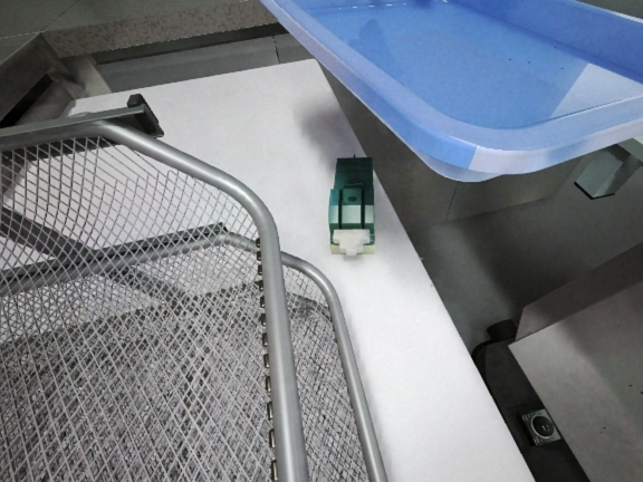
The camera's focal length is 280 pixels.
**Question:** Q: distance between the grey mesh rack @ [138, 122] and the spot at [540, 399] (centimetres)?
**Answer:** 97.6 cm.

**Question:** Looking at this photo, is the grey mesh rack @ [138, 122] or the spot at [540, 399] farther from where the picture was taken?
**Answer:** The spot at [540, 399].

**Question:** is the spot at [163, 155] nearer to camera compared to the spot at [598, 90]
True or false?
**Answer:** True.

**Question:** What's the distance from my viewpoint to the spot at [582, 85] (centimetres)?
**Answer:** 19.0 cm.

